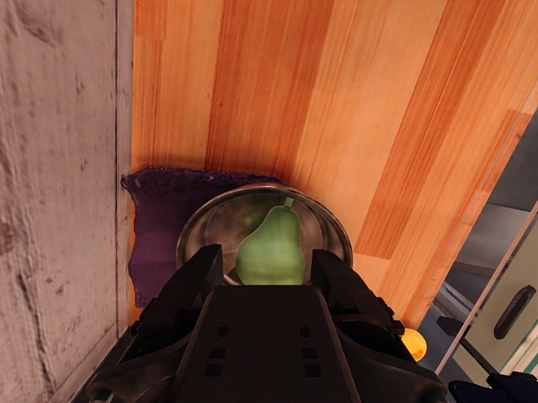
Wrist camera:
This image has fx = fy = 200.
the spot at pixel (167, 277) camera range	14.9 cm
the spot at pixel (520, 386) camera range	18.7 cm
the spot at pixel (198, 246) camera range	13.4 cm
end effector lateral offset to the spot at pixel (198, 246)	4.5 cm to the left
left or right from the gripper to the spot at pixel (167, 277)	left
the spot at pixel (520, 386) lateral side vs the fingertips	right
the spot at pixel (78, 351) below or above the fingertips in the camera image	below
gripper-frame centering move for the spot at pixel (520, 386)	23.3 cm to the right, then 14.7 cm down
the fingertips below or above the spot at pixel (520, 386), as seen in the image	above
